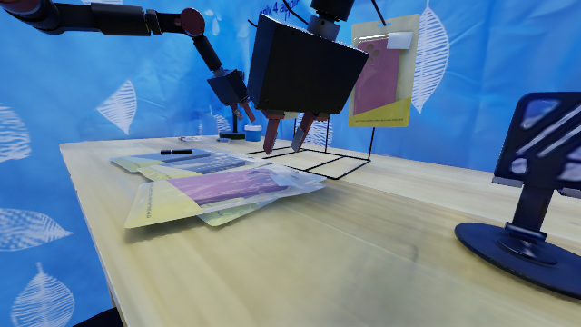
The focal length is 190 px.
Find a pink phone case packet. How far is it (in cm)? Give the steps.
Pixel: (200, 193)
Endpoints: (131, 206), (300, 174)
Size in pixels = √((300 − 131)² + (206 − 174)²) = 172 px
Physical size ≈ 20.9 cm
Distance from the camera = focal length × physical size / size in pixels = 190 × 20.9 / 172 = 23.1 cm
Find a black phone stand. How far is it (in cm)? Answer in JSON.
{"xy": [536, 131], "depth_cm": 16.1}
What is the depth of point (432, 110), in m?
0.49
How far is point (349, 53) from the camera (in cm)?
23.6
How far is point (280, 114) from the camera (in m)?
0.25
